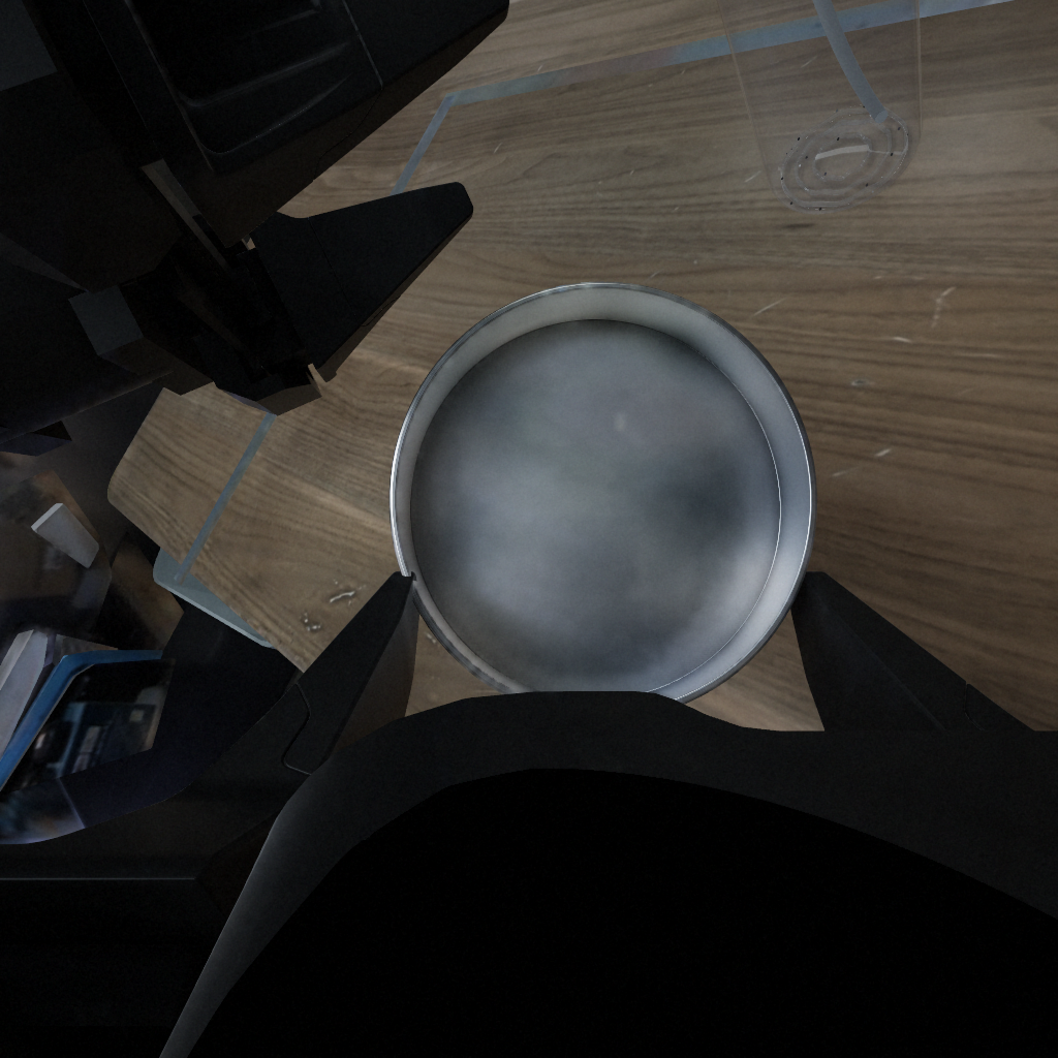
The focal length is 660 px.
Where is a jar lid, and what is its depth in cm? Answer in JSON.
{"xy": [624, 520], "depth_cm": 14.2}
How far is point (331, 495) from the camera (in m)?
0.452
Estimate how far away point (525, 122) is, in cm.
48.6
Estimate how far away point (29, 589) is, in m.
1.332
